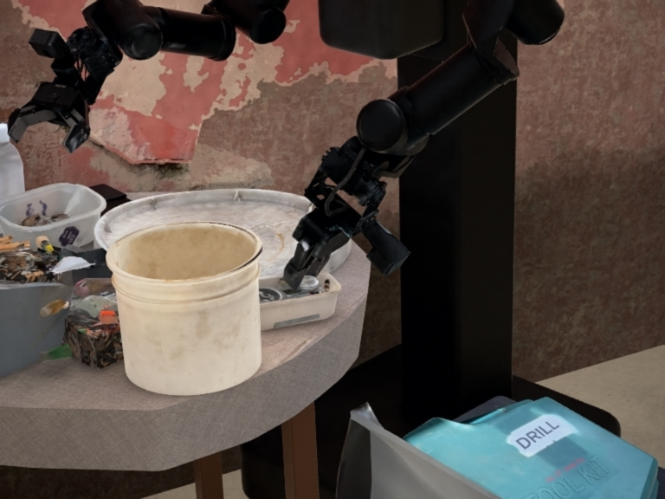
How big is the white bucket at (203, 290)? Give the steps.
Real size ~ 20.0 cm
Edge pixels: (117, 307), (259, 307)
Apparent size = 259 - 117 = 142 px
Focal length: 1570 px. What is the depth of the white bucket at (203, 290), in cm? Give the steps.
Depth = focal length * real size / apparent size = 1570 * 20.0 / 142 = 221.1 cm
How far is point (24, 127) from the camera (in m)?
2.666
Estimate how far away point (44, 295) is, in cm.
228.6
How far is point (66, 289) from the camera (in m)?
2.320
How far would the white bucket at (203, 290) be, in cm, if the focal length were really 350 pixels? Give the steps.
Depth = focal length * real size / apparent size = 350 * 20.0 / 142 = 49.3 cm
